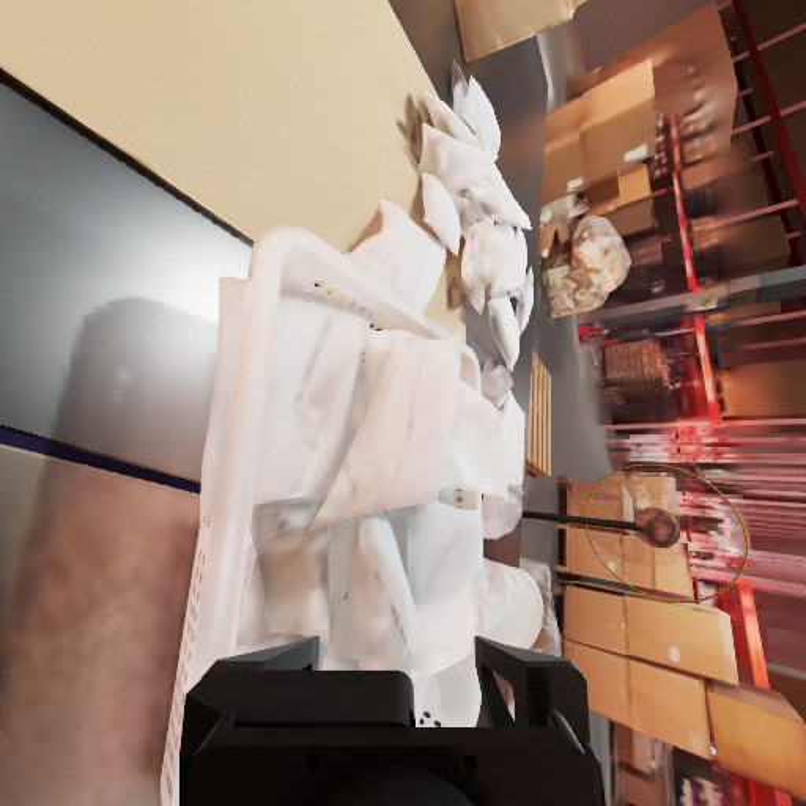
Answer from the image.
Q1. does the gripper need to shift right to line up with the white pouch at pixel (380, 627)
Yes or no?
A1. No.

Q2. Determine the left-right offset of the white envelope at pixel (417, 388) from the fingertips. Answer in a sentence.
A2. The TCP must translate sideways to align with the white envelope at pixel (417, 388), by 1.5 centimetres to the right.

Q3. For the next grasp on the white plastic basket at pixel (287, 263), shift left or shift right? Answer in a sentence.
A3. The white plastic basket at pixel (287, 263) lies to the gripper's left.

Q4. Is the gripper to the left of the spot at pixel (340, 422) in the image? Yes or no?
A4. No.

